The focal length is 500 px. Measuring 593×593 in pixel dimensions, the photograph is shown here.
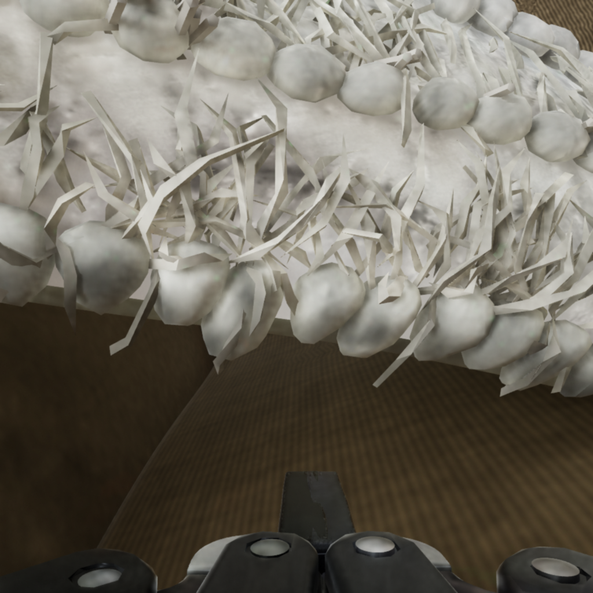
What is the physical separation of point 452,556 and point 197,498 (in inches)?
4.52

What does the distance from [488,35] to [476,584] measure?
15.4 centimetres

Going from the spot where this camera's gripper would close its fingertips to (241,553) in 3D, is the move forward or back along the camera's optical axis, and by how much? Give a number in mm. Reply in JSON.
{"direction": "back", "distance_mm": 45}

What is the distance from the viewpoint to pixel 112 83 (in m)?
0.098

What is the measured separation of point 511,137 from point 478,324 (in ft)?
0.150

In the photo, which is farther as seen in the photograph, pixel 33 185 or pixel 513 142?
pixel 513 142

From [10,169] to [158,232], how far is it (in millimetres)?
28

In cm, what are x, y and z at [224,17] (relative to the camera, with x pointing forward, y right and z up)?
(10.5, -1.5, 5.9)

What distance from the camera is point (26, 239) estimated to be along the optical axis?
9.2 cm

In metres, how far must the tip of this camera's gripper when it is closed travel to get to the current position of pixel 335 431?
0.121

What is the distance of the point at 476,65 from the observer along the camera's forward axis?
13.0 centimetres

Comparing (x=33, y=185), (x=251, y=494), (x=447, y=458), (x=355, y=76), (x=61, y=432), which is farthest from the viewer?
(x=61, y=432)

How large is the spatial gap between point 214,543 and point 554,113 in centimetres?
12.2

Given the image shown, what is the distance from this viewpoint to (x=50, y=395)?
224 millimetres

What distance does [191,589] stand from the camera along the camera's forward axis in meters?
0.060

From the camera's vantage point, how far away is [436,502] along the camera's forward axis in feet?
0.503

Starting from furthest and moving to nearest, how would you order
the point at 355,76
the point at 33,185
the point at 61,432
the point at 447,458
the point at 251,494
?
the point at 61,432, the point at 251,494, the point at 447,458, the point at 355,76, the point at 33,185

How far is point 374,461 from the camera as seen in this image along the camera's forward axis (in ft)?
0.614

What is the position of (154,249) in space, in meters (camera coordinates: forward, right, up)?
(0.105, -0.030, 0.010)

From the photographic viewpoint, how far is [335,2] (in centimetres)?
11.3

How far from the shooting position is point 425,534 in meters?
0.143

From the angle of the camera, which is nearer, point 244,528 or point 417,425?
point 244,528

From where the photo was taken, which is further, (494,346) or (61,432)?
(61,432)

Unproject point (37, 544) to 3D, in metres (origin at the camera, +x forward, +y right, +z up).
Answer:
(0.180, -0.093, -0.089)

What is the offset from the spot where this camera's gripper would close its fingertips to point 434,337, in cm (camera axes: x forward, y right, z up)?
(2.0, 3.1, 3.6)

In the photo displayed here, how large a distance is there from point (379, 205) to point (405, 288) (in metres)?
0.021

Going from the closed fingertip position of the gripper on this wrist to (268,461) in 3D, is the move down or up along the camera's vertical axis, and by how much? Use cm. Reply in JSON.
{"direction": "down", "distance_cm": 2.6}
